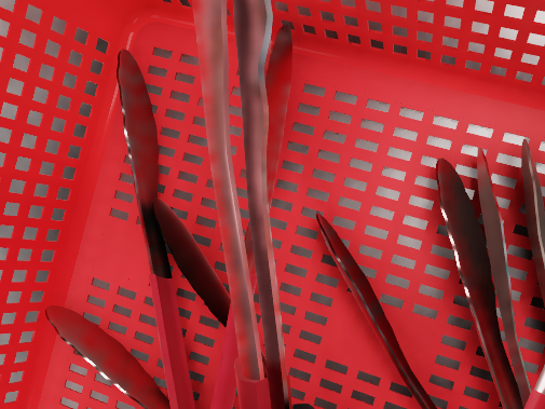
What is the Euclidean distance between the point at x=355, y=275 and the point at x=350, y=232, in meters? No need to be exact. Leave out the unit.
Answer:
0.02
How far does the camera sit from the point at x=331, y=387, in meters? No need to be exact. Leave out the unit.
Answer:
0.32
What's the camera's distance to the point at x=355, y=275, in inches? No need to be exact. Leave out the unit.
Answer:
12
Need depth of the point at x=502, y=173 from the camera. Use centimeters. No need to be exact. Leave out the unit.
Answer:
30
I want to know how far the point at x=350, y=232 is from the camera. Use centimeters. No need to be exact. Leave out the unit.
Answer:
32
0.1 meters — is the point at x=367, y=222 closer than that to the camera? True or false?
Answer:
false
